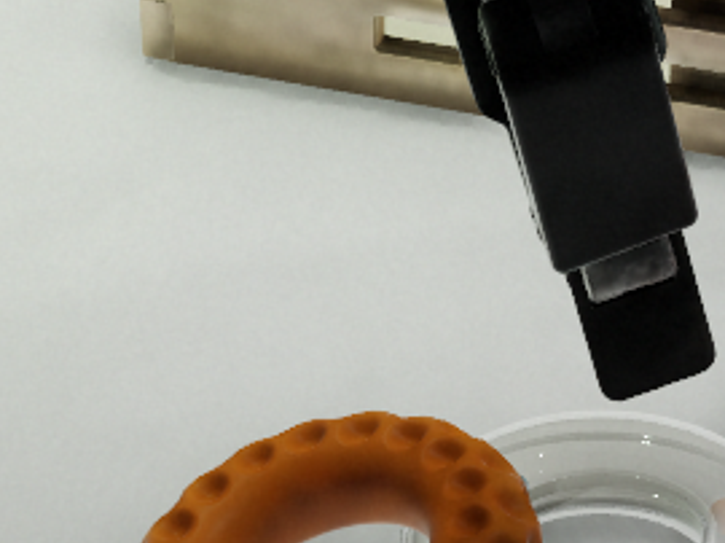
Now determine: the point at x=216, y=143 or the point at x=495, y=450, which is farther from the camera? The point at x=216, y=143
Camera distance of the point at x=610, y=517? 1088 mm
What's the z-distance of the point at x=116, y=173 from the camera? 1211 mm
